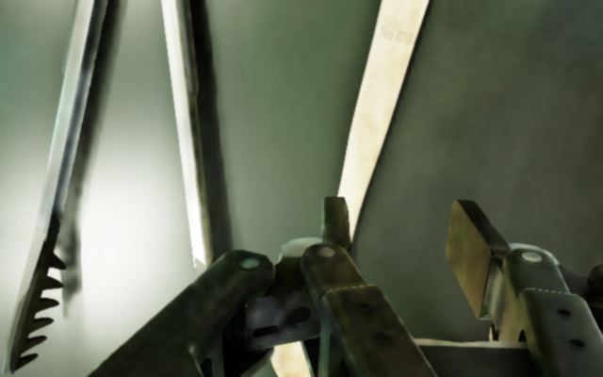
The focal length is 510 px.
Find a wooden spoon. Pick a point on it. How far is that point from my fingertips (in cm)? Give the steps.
Where the fingertips would meet: pixel (394, 224), depth ≈ 17.2 cm
Wooden spoon: pixel (382, 73), depth ≈ 24.5 cm
Ahead = object depth − fingertip depth = 24.5 − 17.2 = 7.3 cm
Right of the fingertips ≈ 0.7 cm
Down from the fingertips ≈ -6.8 cm
Distance = √(ahead² + right² + down²) = √(7.3² + 0.7² + (-6.8)²) = 10.0 cm
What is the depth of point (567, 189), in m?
0.278
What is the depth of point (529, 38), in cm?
24.8
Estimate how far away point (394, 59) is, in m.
0.243
